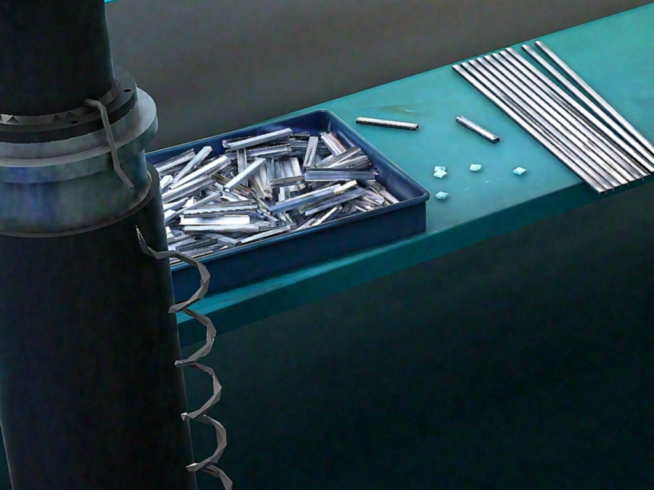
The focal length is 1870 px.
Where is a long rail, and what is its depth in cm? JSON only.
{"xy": [619, 131], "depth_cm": 220.3}
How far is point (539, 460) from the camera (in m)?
2.85
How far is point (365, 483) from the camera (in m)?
2.83
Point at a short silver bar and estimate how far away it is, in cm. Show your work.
Position in the image: (372, 123)
Edge pixels: (355, 120), (418, 127)
Size in pixels = √((418 - 355)² + (127 - 120)²) = 63 px
Actual size ≈ 7.8 cm
Distance = focal length · actual size / size in pixels = 1870 · 7.8 / 63 = 231.5 cm
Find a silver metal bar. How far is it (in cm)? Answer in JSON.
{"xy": [194, 177], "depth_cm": 208.7}
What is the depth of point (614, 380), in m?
3.03
